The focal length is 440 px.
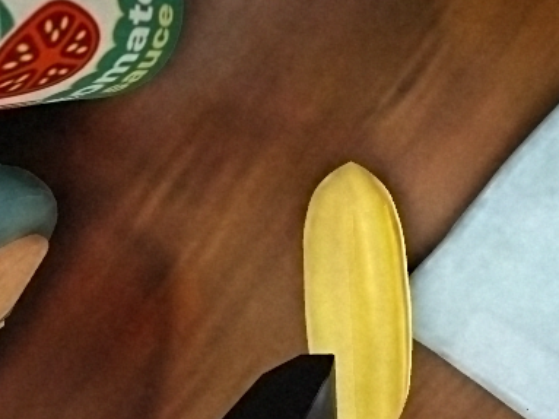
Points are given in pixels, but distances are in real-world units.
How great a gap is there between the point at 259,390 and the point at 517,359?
99 millimetres

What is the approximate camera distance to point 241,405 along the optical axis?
89mm

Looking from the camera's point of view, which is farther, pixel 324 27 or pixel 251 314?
pixel 251 314

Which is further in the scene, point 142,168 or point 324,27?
point 142,168

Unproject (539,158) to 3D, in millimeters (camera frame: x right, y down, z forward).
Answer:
(79, -14, 117)

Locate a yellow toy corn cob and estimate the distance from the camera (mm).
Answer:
(345,240), 123 mm

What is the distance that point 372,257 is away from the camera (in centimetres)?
12.4

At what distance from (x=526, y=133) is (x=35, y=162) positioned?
0.506 feet

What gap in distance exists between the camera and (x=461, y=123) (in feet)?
0.423

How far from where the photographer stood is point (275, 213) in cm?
16.0

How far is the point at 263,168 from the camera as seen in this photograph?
0.510 ft

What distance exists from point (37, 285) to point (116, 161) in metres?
0.050

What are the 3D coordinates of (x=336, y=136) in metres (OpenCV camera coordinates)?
(0.020, -0.024, 0.144)

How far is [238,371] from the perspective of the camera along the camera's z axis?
0.603 ft

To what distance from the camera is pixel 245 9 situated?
0.459 feet

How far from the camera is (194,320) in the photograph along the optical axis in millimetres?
182
